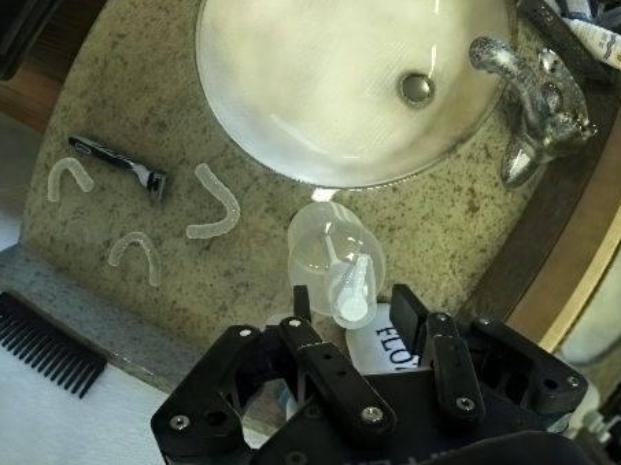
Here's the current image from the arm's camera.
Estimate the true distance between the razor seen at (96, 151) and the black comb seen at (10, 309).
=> 19.3 cm
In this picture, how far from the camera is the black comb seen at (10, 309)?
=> 23.9 cm
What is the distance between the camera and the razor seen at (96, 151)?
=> 29.3 cm
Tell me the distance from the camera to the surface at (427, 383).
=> 9.0 cm
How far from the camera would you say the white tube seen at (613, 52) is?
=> 22.5 cm
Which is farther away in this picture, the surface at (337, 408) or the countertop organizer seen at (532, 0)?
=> the countertop organizer seen at (532, 0)
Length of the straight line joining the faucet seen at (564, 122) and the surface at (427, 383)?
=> 31.2 cm
